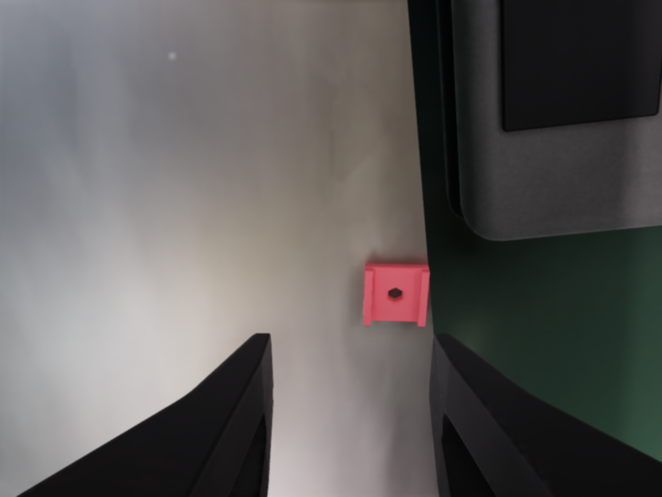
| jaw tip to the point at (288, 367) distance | 4.2 cm |
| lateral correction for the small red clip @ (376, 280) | Right 0.6 cm |
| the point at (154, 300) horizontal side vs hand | Left |
